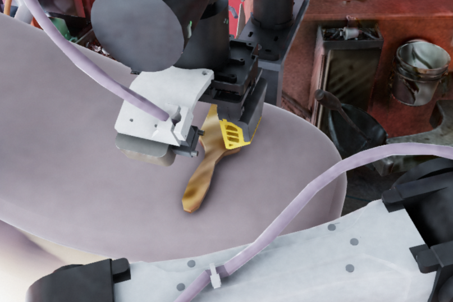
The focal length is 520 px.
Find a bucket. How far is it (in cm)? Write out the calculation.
Pixel: (430, 57)
Edges: (395, 61), (450, 61)
Apparent size = 450 - 395 = 55 px
Actual size: about 12.5 cm
Depth = focal length * actual size / apparent size = 520 * 12.5 / 55 = 118.2 cm
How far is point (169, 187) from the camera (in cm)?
56.9
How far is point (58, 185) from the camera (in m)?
0.581
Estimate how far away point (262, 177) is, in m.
0.575
